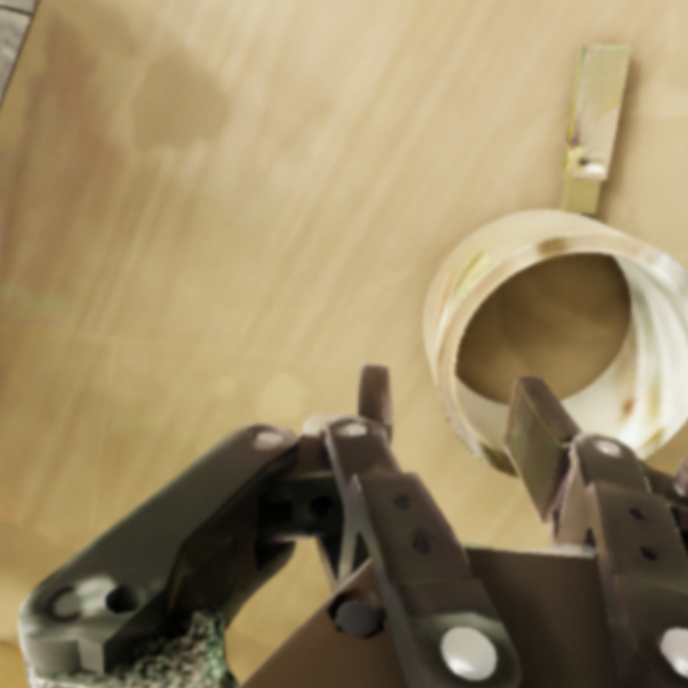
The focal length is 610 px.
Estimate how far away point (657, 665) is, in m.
0.068
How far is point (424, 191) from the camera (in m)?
0.230
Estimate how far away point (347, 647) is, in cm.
7.6
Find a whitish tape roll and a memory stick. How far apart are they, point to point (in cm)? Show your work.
Whitish tape roll: at (665, 351), depth ≈ 21.7 cm
Memory stick: at (581, 177), depth ≈ 22.0 cm
Difference in the image plane ≈ 6.9 cm
Depth difference = 22.0 - 21.7 = 0.3 cm
Straight-line distance = √(difference in the image plane² + depth difference²) = √(6.9² + 0.3²) = 6.9 cm
